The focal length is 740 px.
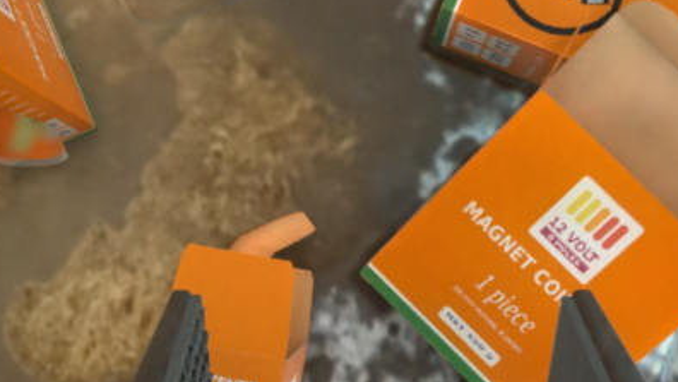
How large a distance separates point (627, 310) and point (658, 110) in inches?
3.50

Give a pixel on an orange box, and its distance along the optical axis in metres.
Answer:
(579, 180), 0.291 metres

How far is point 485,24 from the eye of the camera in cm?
33.0

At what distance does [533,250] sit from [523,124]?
0.167 feet

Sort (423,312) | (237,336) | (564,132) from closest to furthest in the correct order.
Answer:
(237,336)
(564,132)
(423,312)

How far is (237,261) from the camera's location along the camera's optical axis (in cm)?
26.1

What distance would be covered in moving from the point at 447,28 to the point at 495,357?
6.00 inches

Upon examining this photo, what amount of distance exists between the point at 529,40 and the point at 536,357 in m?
0.137

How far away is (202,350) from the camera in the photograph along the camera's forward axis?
15.2 centimetres

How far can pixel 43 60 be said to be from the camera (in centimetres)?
33.5

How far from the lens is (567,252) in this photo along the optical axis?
11.63 inches

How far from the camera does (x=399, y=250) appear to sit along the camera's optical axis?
1.021 ft

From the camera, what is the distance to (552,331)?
0.300 metres

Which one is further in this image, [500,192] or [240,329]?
[500,192]

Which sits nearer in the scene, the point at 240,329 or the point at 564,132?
the point at 240,329

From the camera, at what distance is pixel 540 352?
0.303 m

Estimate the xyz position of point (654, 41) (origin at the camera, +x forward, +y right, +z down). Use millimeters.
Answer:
(310, 131, -62)

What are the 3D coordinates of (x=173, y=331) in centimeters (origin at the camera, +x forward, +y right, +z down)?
(14.2, -3.2, 2.7)
